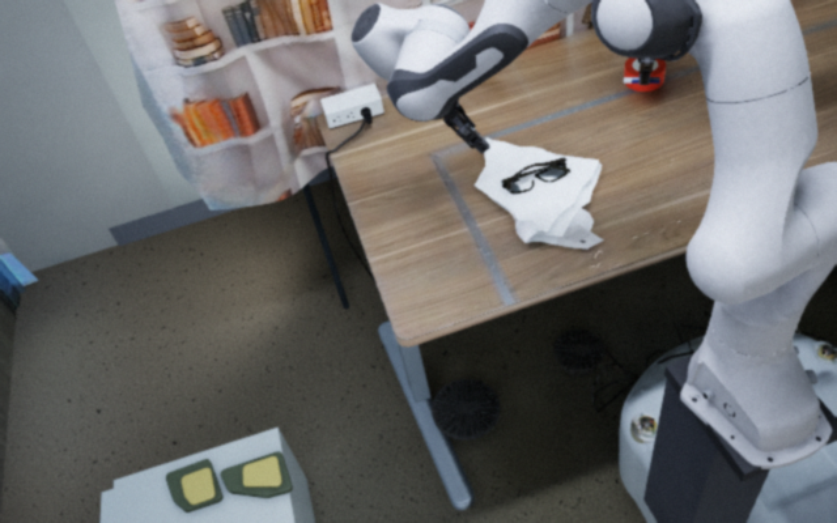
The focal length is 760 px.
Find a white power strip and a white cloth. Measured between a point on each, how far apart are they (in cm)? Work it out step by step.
White power strip: pixel (341, 113), depth ≈ 175.6 cm
White cloth: pixel (548, 217), depth ≈ 146.9 cm
Difference in the image plane ≈ 50.2 cm
Depth difference = 175.6 − 146.9 = 28.7 cm
Distance = √(difference in the image plane² + depth difference²) = √(50.2² + 28.7²) = 57.8 cm
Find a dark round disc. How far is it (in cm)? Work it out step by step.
Location: (468, 399)
Edge pixels: (431, 409), (500, 409)
Apparent span = 500 − 431 = 69 px
Real span ≈ 19.7 cm
Distance from the camera = focal length × real span ÷ apparent span = 760 × 19.7 ÷ 69 = 217.0 cm
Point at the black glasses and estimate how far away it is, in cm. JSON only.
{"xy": [555, 169], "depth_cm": 156.4}
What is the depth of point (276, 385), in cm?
236.4
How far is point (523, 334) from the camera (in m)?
2.361
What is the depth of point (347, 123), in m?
1.782
